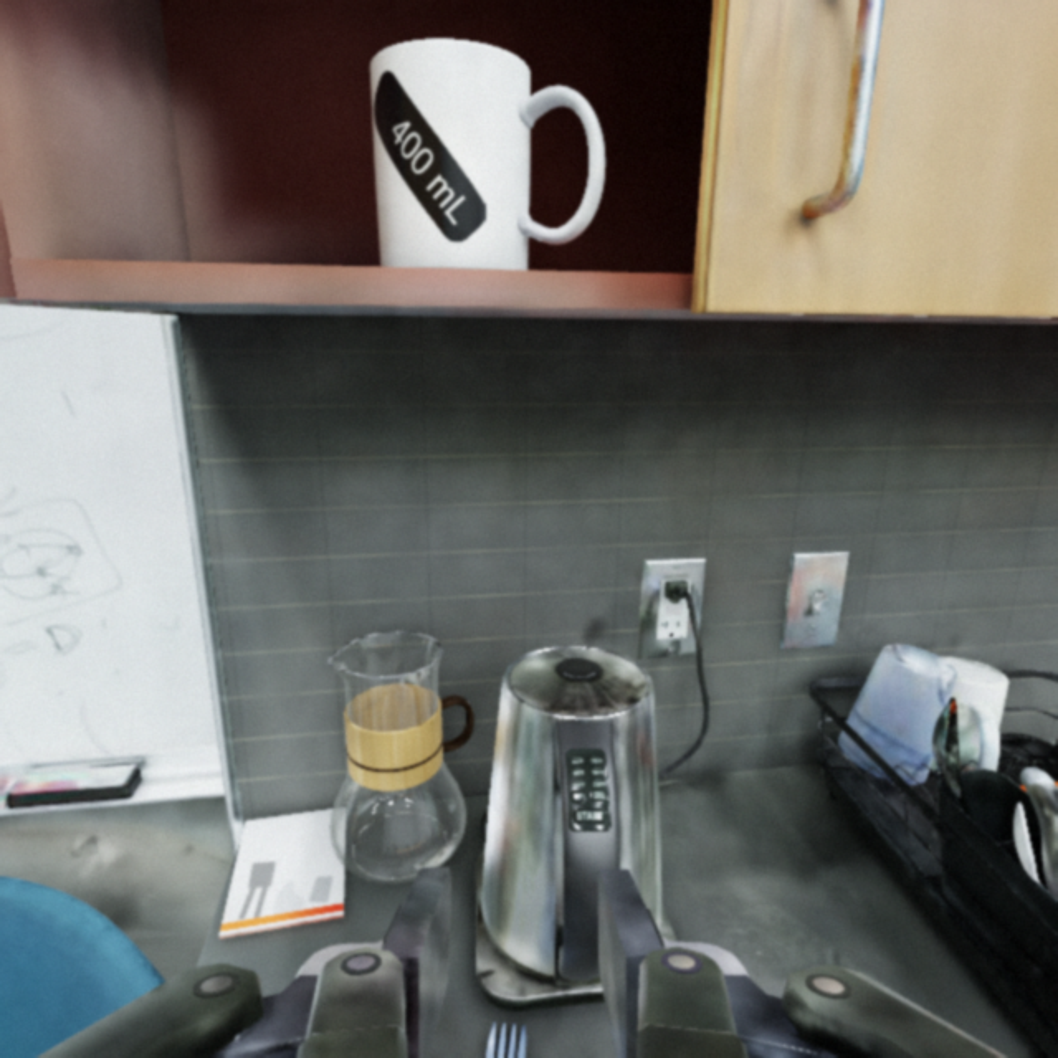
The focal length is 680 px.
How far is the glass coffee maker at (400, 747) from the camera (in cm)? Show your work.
Actual span: about 22.5 cm
Edge pixels: (400, 631), (402, 882)
Apparent span = sqrt((402 - 400)^2 + (882 - 631)^2) = 251 px
Distance = focal length * actual span / apparent span = 680 * 22.5 / 251 = 61.0 cm
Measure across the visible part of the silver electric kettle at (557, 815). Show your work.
Actual span: about 13.4 cm
Edge pixels: (488, 815), (659, 815)
Apparent span = 659 - 488 = 171 px
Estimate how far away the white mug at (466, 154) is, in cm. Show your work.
Actual span: about 12.1 cm
Edge pixels: (373, 154), (604, 154)
Apparent span = 604 - 373 = 231 px
Distance = focal length * actual span / apparent span = 680 * 12.1 / 231 = 35.6 cm
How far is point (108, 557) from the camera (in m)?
0.77
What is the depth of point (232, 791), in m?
0.71
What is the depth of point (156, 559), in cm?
78.1
